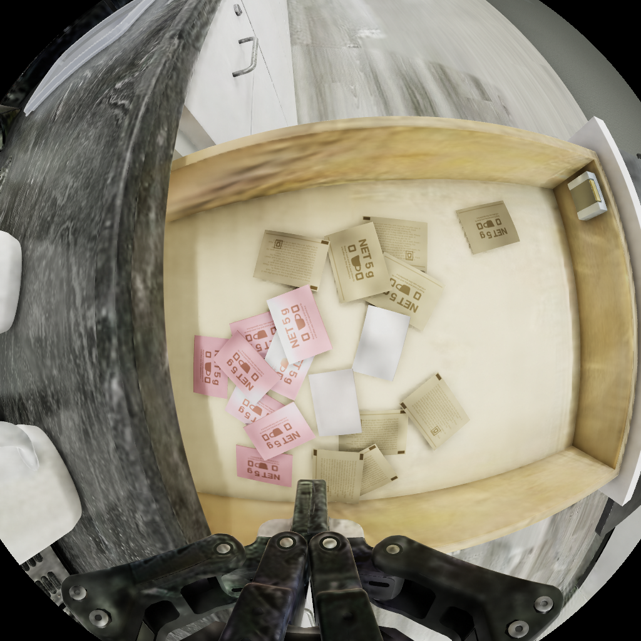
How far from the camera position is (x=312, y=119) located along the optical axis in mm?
972

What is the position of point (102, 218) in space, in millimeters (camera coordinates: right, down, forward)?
(-98, -46, 86)

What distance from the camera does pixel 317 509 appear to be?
0.081 meters

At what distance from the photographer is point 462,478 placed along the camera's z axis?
21.3 cm

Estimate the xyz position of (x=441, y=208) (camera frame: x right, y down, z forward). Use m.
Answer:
(0.115, -0.106, 0.220)

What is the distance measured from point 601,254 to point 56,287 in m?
0.423

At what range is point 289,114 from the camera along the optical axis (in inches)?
26.31

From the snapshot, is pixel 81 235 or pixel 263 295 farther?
pixel 263 295

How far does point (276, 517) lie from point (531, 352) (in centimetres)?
29.6

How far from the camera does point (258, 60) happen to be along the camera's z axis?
331 mm

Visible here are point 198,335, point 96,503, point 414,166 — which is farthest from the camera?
point 198,335

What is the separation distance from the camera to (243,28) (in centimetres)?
23.7

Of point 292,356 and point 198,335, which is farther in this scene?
point 198,335

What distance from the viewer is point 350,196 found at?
0.230 m

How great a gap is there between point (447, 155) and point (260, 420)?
11.33 inches

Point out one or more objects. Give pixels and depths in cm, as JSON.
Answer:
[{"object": "brown packet", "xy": [290, 250], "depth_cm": 22.9}, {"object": "white packet", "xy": [379, 338], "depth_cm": 22.0}, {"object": "cabinet door", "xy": [274, 59], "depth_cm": 47.0}, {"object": "pink packet", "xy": [302, 321], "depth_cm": 22.2}]

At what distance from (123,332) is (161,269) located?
0.137 feet

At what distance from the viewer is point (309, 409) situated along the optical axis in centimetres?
23.0
